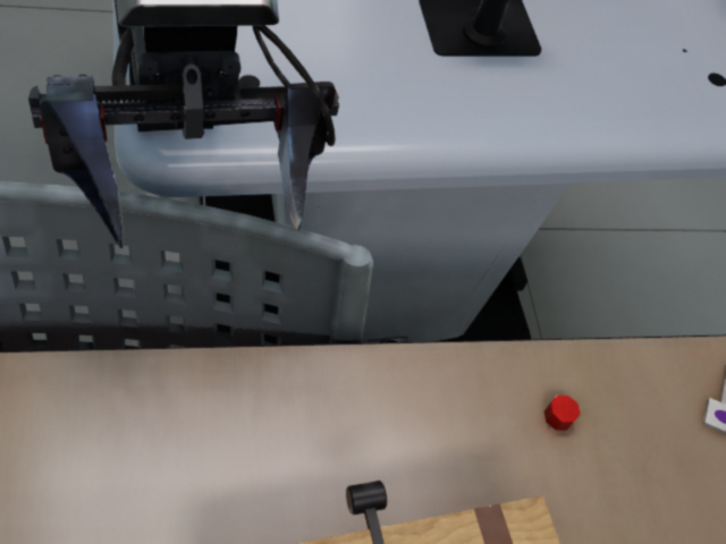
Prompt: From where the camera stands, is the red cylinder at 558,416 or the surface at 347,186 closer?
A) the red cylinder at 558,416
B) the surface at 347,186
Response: A

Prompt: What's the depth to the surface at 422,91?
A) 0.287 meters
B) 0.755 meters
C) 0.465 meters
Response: B

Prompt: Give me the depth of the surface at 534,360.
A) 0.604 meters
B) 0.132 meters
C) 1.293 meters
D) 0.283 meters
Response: A

